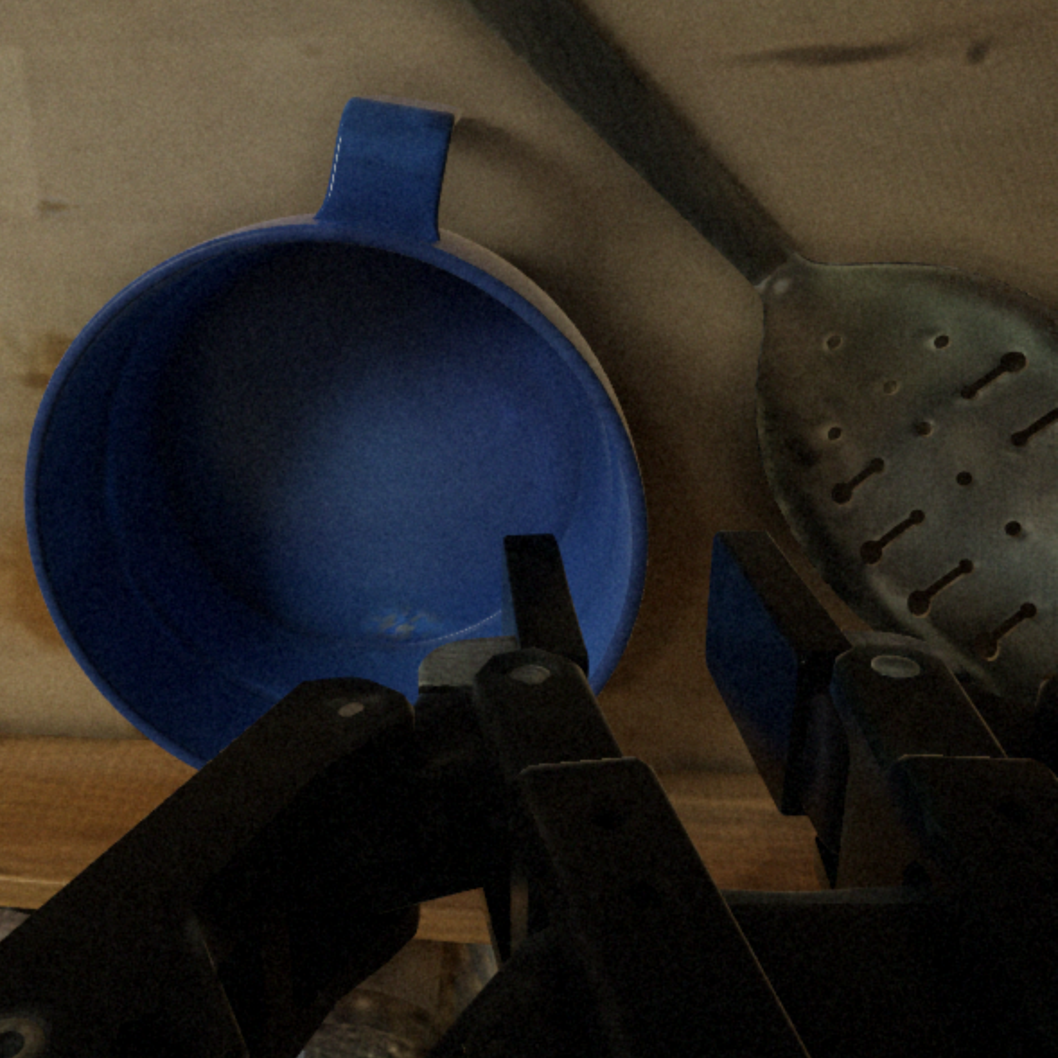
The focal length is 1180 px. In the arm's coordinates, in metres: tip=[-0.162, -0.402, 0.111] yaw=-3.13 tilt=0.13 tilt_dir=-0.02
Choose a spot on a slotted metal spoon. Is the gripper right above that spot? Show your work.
Slotted metal spoon: at (850, 306)
Where the gripper would land: (615, 472)
Error right in the picture ~ 0.042 m
Error up in the picture ~ 0.027 m
Picture right, in the arm's axes = (cos(yaw), sin(yaw)) = (cos(-3.13), sin(-3.13)) = (-1.000, -0.012)
Picture up, in the arm's axes = (-sin(yaw), cos(yaw)) = (0.012, -1.000)
Move = error right * picture right + error up * picture up = 0.042 * (-1.000, -0.012) + 0.027 * (0.012, -1.000) = (-0.042, -0.028) m
New position = tip + move = (-0.162, -0.402) + (-0.042, -0.028) = (-0.204, -0.430) m
Length of the move = sqrt((-0.042)**2 + (-0.028)**2) = 0.050 m
Lined up (within 0.02 m)? 0.050 >= 0.02, so no
